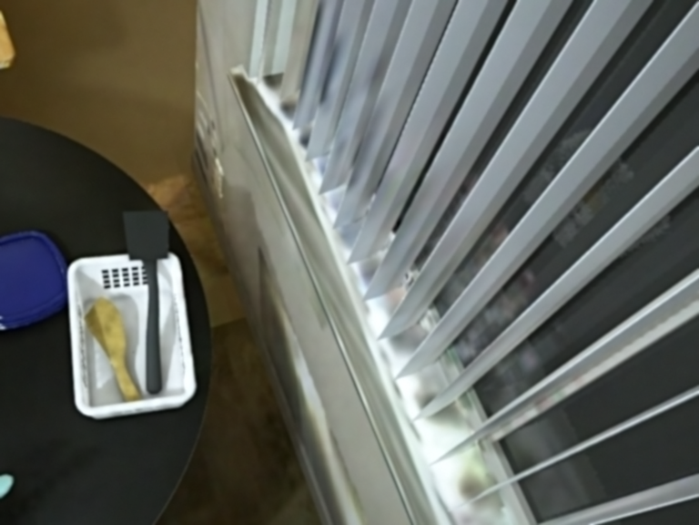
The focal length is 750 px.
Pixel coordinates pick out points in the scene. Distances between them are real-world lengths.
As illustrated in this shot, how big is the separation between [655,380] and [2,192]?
4.124ft

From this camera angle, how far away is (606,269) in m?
0.888

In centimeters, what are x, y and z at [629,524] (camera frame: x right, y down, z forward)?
(36.7, 34.3, 98.3)

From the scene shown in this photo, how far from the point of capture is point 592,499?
1047 millimetres

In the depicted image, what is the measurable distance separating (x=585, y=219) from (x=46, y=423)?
38.59 inches

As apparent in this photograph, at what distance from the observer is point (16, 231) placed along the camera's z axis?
1.470 meters

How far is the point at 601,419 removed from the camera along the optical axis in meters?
0.979

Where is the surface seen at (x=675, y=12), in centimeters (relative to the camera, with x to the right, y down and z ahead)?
(30.4, -23.3, 69.8)

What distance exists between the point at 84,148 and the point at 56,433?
60.5 centimetres

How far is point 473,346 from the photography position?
4.131 feet

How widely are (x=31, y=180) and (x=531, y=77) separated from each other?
41.74 inches

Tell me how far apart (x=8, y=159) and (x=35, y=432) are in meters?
0.575

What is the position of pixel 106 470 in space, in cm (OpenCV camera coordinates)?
(-42.4, 36.3, 130.9)

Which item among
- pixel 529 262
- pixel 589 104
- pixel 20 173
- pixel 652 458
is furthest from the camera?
pixel 20 173

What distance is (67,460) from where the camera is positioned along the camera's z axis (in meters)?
1.302

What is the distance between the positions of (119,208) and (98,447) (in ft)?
1.602

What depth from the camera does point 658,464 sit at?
2.938ft

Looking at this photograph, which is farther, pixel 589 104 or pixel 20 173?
pixel 20 173

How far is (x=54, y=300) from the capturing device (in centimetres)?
139.2

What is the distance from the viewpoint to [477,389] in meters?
1.290

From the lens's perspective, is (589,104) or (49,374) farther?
(49,374)

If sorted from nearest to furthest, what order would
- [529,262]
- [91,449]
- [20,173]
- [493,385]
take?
1. [529,262]
2. [493,385]
3. [91,449]
4. [20,173]

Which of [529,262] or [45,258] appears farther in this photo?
[45,258]
